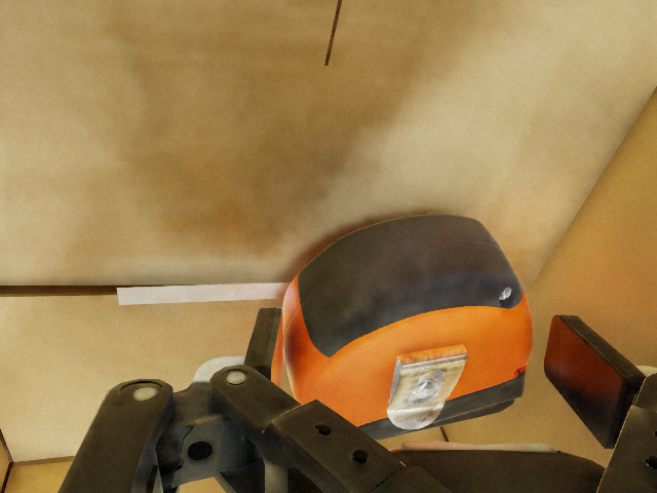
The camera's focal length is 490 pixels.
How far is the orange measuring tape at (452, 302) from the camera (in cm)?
14.2
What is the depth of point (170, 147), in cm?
13.4
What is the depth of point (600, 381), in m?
0.129
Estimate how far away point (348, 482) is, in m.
0.076
